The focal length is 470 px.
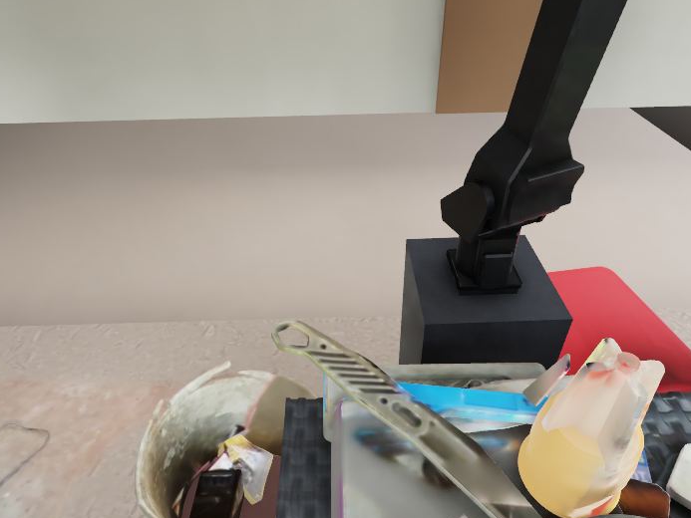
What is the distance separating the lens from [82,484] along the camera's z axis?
102.6 cm

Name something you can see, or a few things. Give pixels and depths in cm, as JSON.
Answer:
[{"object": "bottle", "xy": [555, 472], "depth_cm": 22.6}, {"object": "long slotted grey strip", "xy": [379, 388], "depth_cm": 26.1}]

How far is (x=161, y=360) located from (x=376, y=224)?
0.927 meters

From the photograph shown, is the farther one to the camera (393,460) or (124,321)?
(124,321)

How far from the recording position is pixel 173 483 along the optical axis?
33.55 inches

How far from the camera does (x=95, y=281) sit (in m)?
1.584

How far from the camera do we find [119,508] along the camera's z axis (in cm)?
98.4

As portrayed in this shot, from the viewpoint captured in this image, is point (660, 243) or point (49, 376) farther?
point (660, 243)

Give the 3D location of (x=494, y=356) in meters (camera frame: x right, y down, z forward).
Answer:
(0.150, 0.098, 0.472)

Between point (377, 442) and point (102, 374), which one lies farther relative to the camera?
point (102, 374)

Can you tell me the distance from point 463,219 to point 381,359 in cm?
92.4

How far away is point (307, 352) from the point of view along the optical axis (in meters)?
0.273

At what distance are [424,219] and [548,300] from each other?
55.53 inches

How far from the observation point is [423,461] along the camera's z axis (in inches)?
10.37

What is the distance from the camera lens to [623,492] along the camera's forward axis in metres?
0.281

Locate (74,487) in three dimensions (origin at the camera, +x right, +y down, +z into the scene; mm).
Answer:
(-595, 502, 1021)

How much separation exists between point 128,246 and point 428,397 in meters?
1.709

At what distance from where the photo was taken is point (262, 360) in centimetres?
129.8
